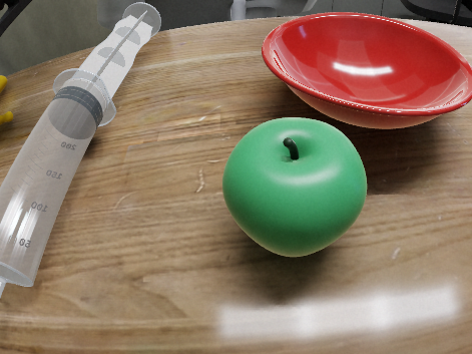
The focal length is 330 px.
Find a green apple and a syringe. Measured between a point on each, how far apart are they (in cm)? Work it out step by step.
Green apple: pixel (304, 205), depth ≈ 12.6 cm
Syringe: pixel (8, 246), depth ≈ 14.0 cm
Offset across the image ≈ 16.6 cm
Depth offset = 14.0 - 12.6 = 1.4 cm
Straight-line distance = √(offset across the image² + depth offset²) = √(16.6² + 1.4²) = 16.7 cm
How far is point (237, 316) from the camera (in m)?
0.16
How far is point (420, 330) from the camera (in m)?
0.15
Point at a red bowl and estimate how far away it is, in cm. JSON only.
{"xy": [305, 55], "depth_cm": 26.0}
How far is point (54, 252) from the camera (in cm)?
18.4
